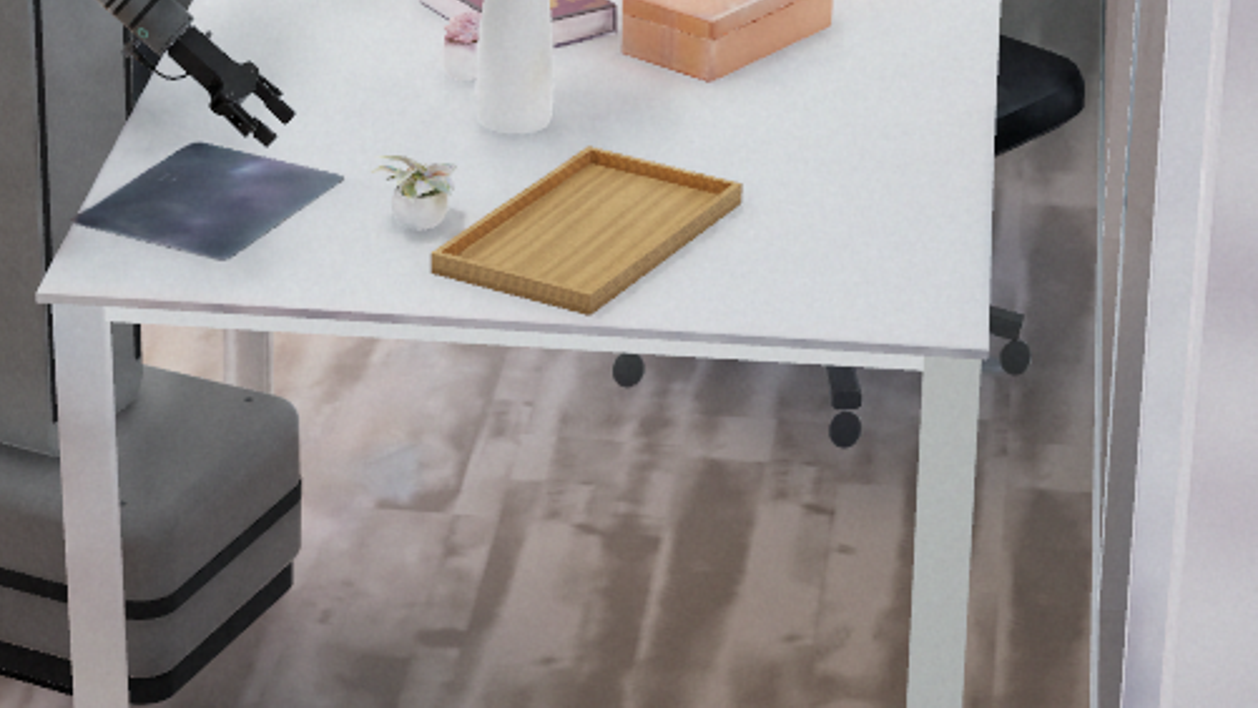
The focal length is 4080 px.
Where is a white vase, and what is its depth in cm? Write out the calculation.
Location: (505, 96)
Endpoints: (479, 31), (552, 31)
Apparent size = 552 - 479 = 73 px
Actual size ~ 8.5 cm
Depth = focal length * actual size / apparent size = 4080 * 8.5 / 73 = 475.1 cm
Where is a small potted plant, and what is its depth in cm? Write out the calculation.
Location: (425, 189)
Endpoints: (405, 225), (416, 161)
Apparent size = sqrt((416 - 405)**2 + (225 - 161)**2) = 65 px
Actual size ~ 7.3 cm
Depth = focal length * actual size / apparent size = 4080 * 7.3 / 65 = 458.2 cm
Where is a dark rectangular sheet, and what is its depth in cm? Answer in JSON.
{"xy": [222, 202], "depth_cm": 459.5}
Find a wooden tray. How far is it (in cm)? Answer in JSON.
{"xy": [558, 292], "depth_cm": 434.1}
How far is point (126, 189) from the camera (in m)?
4.627
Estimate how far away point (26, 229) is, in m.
4.906
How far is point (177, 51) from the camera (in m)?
4.382
